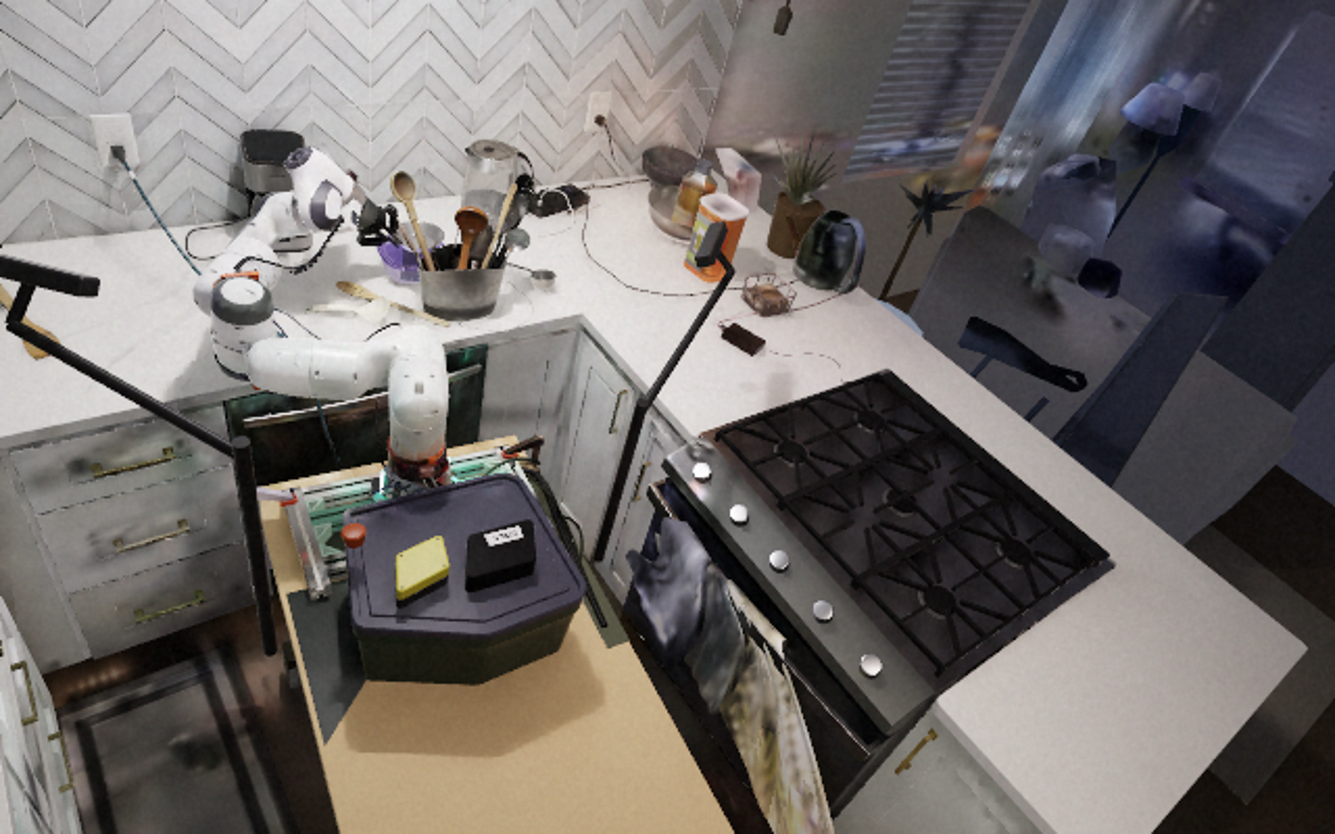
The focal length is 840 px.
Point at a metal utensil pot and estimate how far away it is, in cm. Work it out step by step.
Pixel: (443, 290)
Endpoints: (419, 274), (498, 293)
Apparent size = √((498 - 419)² + (293 - 274)²) = 81 px
True size ≈ 19.5 cm
Distance = focal length · true size / apparent size = 840 · 19.5 / 81 = 202.2 cm
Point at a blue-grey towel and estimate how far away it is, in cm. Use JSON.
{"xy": [683, 620], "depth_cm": 196.6}
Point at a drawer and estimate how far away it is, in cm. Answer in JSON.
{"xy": [111, 611], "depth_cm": 200.1}
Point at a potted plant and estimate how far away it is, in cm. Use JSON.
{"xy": [808, 209], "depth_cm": 265.6}
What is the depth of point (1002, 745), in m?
1.552
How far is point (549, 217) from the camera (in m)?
2.570
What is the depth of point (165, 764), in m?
2.048
